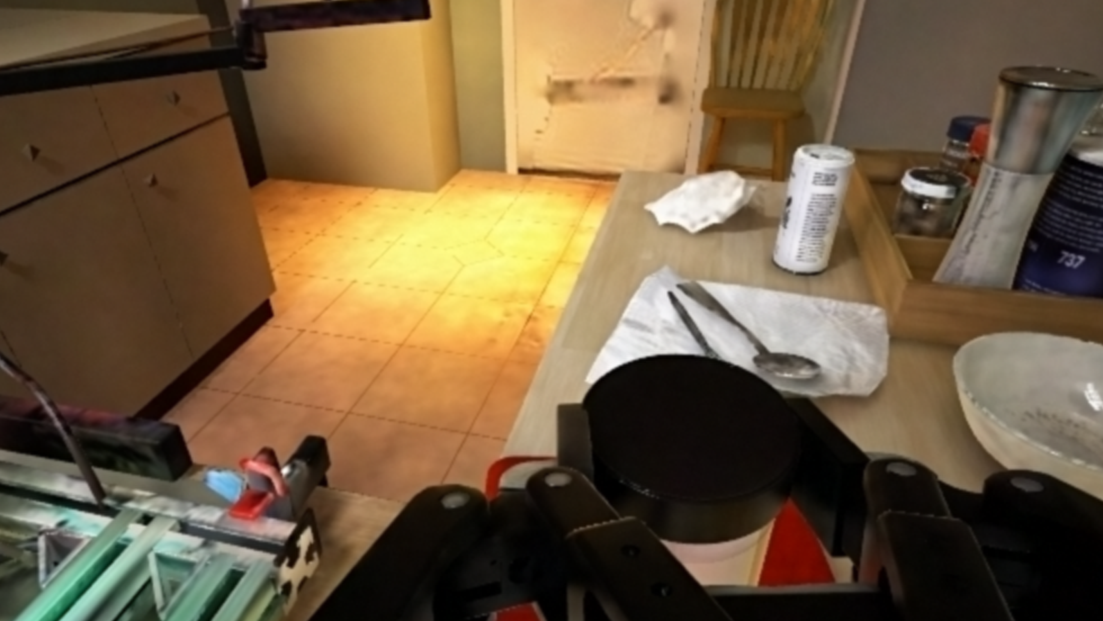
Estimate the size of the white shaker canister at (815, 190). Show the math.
Physical size ~ 12.0 cm
Edge pixels: (795, 274), (827, 145)
Size in pixels = sqrt((827 - 795)**2 + (274 - 145)**2) = 133 px
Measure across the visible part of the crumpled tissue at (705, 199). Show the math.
Physical size ~ 10.5 cm
Edge pixels: (656, 216), (752, 184)
Size in pixels = sqrt((752 - 656)**2 + (216 - 184)**2) = 101 px
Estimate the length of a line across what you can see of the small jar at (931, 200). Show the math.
Physical size ~ 6.3 cm
Edge pixels: (923, 235), (940, 169)
Size in pixels = sqrt((940 - 923)**2 + (235 - 169)**2) = 68 px
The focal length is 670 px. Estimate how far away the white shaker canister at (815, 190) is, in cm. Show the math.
Depth = focal length * physical size / size in pixels = 670 * 12.0 / 133 = 60.5 cm
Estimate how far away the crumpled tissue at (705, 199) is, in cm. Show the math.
Depth = focal length * physical size / size in pixels = 670 * 10.5 / 101 = 69.7 cm
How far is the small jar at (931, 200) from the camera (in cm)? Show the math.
Depth = focal length * physical size / size in pixels = 670 * 6.3 / 68 = 62.1 cm
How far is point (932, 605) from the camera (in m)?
0.081
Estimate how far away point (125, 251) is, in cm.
163.4
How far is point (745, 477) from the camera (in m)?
0.141
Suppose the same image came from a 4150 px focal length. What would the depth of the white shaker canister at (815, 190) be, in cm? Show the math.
Depth = focal length * physical size / size in pixels = 4150 * 12.0 / 133 = 374.4 cm
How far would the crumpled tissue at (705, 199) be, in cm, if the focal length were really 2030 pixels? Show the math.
Depth = focal length * physical size / size in pixels = 2030 * 10.5 / 101 = 211.0 cm
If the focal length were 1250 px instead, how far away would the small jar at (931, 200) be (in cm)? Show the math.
Depth = focal length * physical size / size in pixels = 1250 * 6.3 / 68 = 115.8 cm
